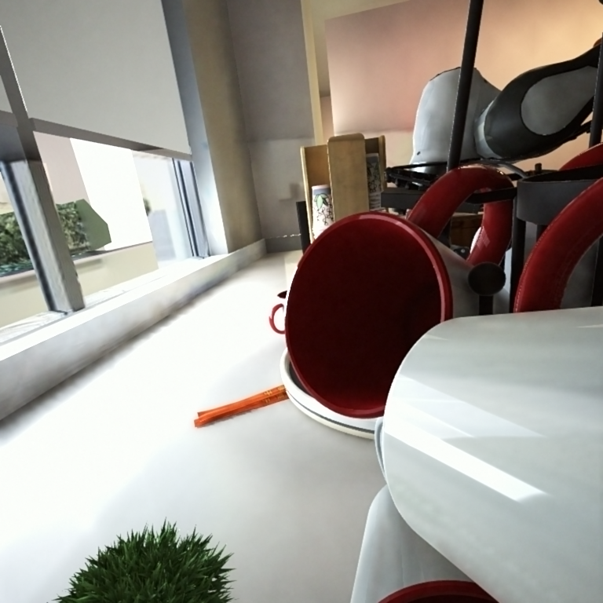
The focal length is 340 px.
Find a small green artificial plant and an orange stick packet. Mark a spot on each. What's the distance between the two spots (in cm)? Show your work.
Small green artificial plant: at (161, 568), depth: about 21.2 cm
Orange stick packet: at (268, 395), depth: about 59.2 cm
Offset in the image plane: about 2.9 cm
Depth offset = 59.2 - 21.2 = 38.0 cm
Total distance = sqrt(offset in the image plane^2 + depth offset^2) = sqrt(2.9^2 + 38.0^2) = 38.1 cm
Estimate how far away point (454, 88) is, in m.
0.480
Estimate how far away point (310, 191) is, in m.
0.981
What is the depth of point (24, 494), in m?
0.447
